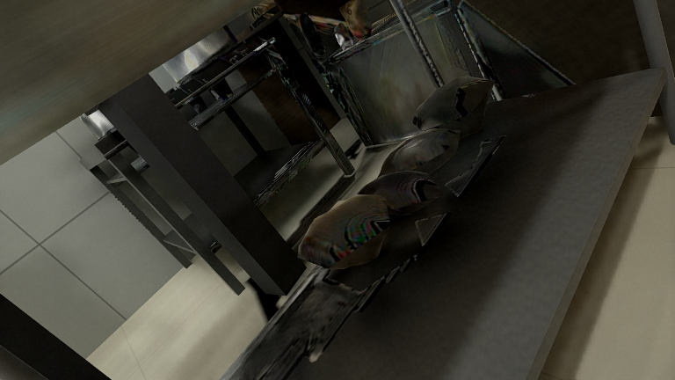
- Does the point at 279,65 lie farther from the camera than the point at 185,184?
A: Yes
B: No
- A
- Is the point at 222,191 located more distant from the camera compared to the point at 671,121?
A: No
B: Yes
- B
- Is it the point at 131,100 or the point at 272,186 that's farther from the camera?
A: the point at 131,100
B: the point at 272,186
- B
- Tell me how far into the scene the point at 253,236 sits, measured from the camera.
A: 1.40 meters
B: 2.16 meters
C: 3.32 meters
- A
